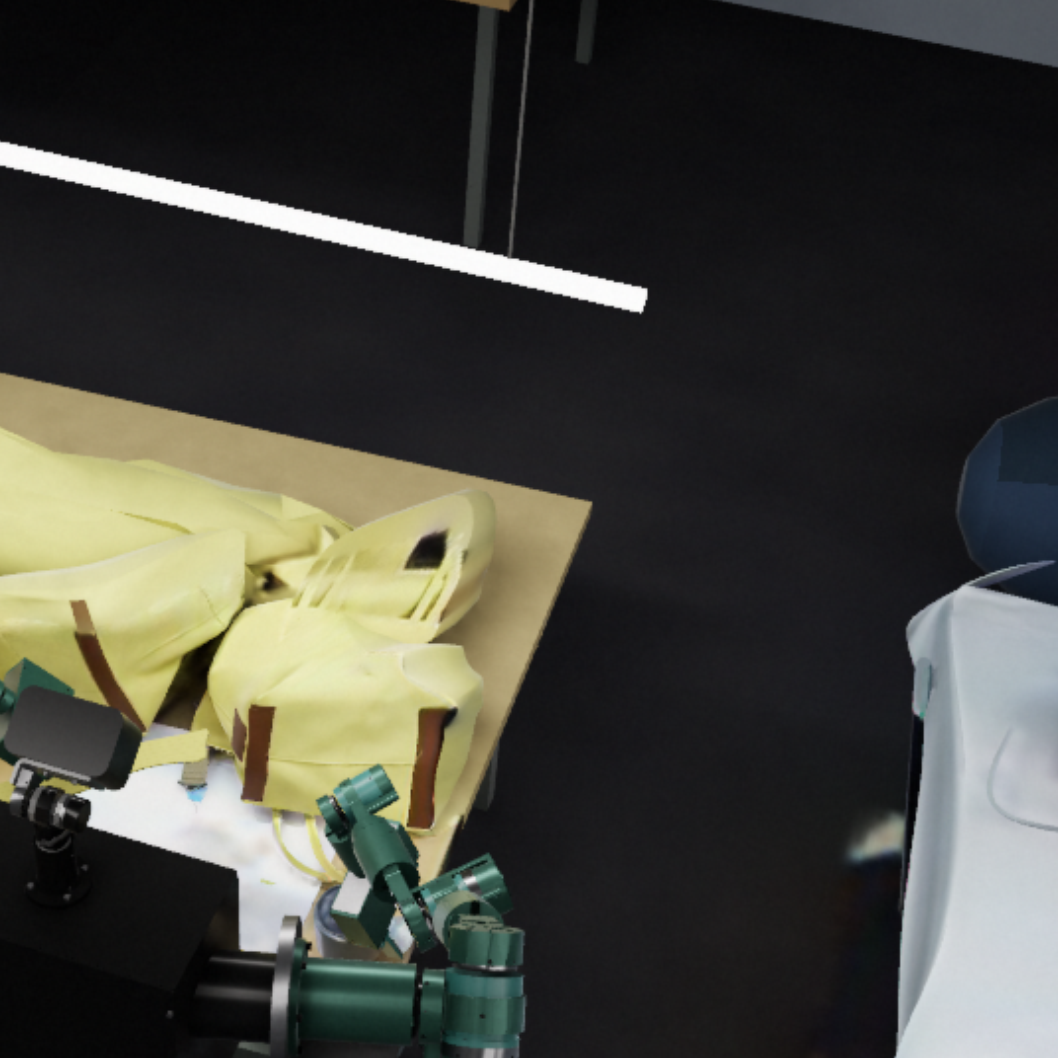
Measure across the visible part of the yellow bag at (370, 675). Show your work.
Real span ≈ 39.8 cm
Opposite edges: (228, 630), (479, 711)
Span in pixels = √((479 - 228)² + (711 - 630)²) = 264 px
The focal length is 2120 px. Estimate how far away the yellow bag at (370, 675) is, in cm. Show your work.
Depth = focal length × real span / span in pixels = 2120 × 39.8 / 264 = 319.6 cm
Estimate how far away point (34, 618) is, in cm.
314.4
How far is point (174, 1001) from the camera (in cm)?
202.8
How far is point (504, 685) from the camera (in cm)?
333.9
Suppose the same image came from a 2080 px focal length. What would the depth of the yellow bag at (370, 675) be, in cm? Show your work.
Depth = focal length × real span / span in pixels = 2080 × 39.8 / 264 = 313.6 cm
